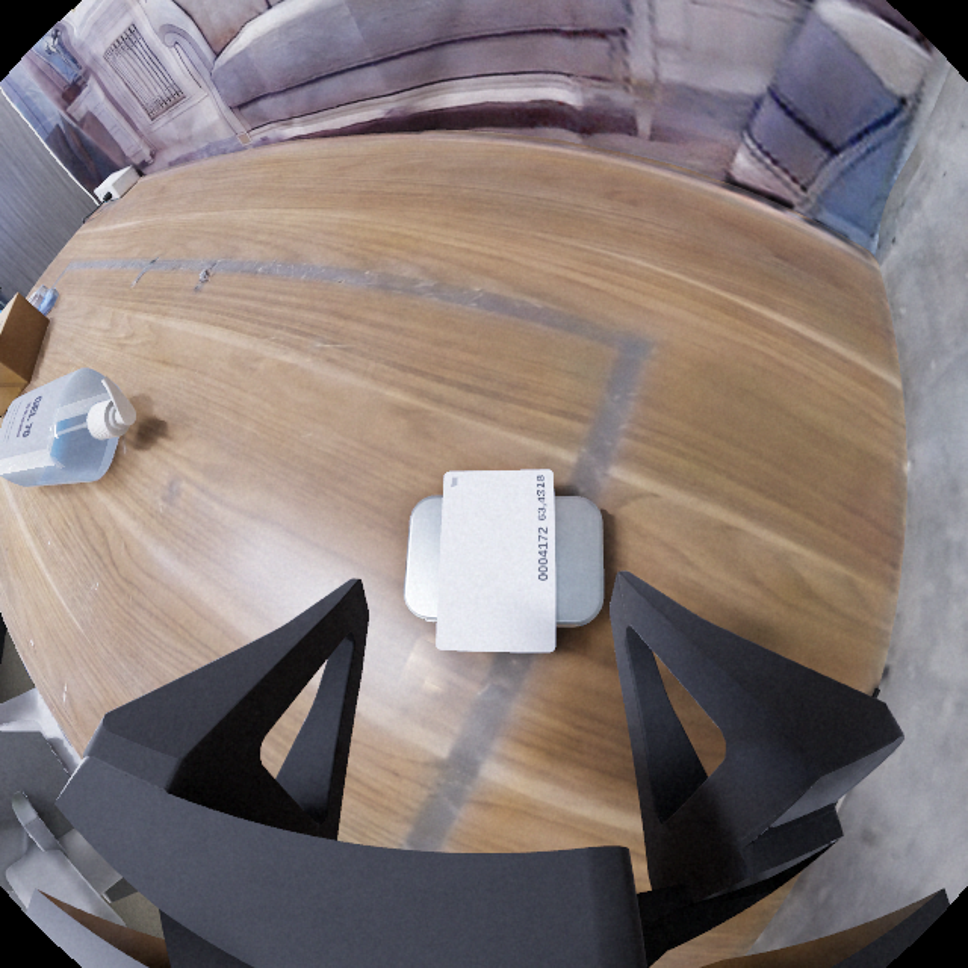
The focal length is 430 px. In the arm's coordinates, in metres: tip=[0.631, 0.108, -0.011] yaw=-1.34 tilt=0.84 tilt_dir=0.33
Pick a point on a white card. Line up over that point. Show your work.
White card: at (518, 560)
Where the gripper would land: (508, 612)
Gap right in the image ≈ 0.005 m
Gap up in the image ≈ 0.024 m
Image right, in the arm's axes = (cos(yaw), sin(yaw)) = (cos(-1.34), sin(-1.34)) = (0.229, -0.973)
Image up, in the arm's axes = (-sin(yaw), cos(yaw)) = (0.973, 0.229)
Move = gap right × image right + gap up × image up = 0.005 × (0.229, -0.973) + 0.024 × (0.973, 0.229) = (0.024, 0.001) m
New position = tip + move = (0.631, 0.108) + (0.024, 0.001) = (0.655, 0.109) m
Length of the move = √(0.024² + 0.001²) = 0.024 m
Lined up before the move (within 0.02 m)? 0.024 ≥ 0.02, so no
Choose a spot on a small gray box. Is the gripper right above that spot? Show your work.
Small gray box: at (570, 525)
Where the gripper would land: (508, 612)
Gap right in the image ≈ 0.030 m
Gap up in the image ≈ 0.040 m
Image right, in the arm's axes = (cos(yaw), sin(yaw)) = (cos(-1.34), sin(-1.34)) = (0.229, -0.973)
Image up, in the arm's axes = (-sin(yaw), cos(yaw)) = (0.973, 0.229)
Move = gap right × image right + gap up × image up = 0.030 × (0.229, -0.973) + 0.040 × (0.973, 0.229) = (0.046, -0.020) m
New position = tip + move = (0.631, 0.108) + (0.046, -0.020) = (0.677, 0.088) m
Length of the move = √(0.046² + (-0.020)²) = 0.050 m
Lined up (within 0.02 m)? 0.050 ≥ 0.02, so no
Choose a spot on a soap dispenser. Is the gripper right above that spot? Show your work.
Soap dispenser: at (44, 433)
Where the gripper would land: (508, 612)
Gap right in the image ≈ -0.367 m
Gap up in the image ≈ 0.104 m
Image right, in the arm's axes = (cos(yaw), sin(yaw)) = (cos(-1.34), sin(-1.34)) = (0.229, -0.973)
Image up, in the arm's axes = (-sin(yaw), cos(yaw)) = (0.973, 0.229)
Move = gap right × image right + gap up × image up = -0.367 × (0.229, -0.973) + 0.104 × (0.973, 0.229) = (0.017, 0.381) m
New position = tip + move = (0.631, 0.108) + (0.017, 0.381) = (0.648, 0.489) m
Length of the move = √(0.017² + 0.381²) = 0.381 m
Lined up (within 0.02 m)? 0.381 ≥ 0.02, so no
